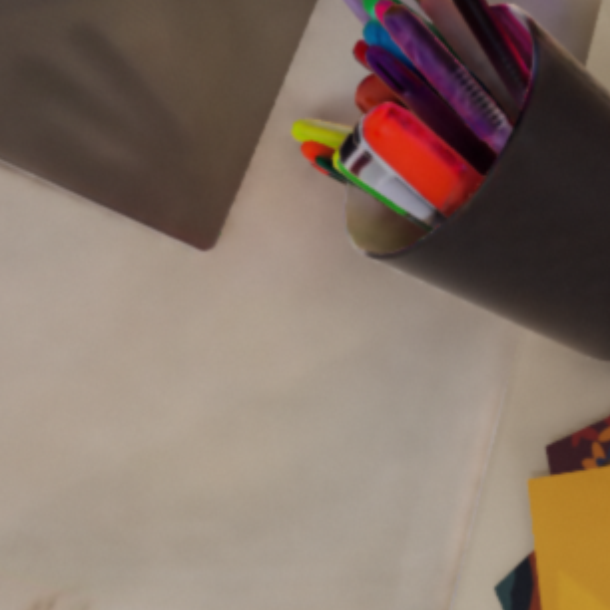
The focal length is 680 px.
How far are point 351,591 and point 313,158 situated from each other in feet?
0.517

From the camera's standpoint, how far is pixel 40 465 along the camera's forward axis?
8.51 inches

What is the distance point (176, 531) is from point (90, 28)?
0.162m

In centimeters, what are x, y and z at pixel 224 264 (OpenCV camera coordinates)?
(-2.7, -1.5, 24.1)

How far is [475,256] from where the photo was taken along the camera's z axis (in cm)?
18.3

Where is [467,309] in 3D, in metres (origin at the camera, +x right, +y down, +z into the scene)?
(0.071, 0.001, 0.291)

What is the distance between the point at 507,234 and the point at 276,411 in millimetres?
112

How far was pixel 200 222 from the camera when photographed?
233 millimetres

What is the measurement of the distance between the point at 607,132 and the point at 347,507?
6.40 inches

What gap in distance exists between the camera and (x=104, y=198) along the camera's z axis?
0.719 ft

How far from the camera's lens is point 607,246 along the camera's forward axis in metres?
0.186

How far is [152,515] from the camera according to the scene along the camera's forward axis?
23.1 cm

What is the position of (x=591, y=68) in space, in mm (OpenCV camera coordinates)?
(140, -115, 309)

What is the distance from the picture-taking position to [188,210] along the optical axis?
231mm

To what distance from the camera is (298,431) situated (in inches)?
9.99

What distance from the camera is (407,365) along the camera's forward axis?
276 millimetres
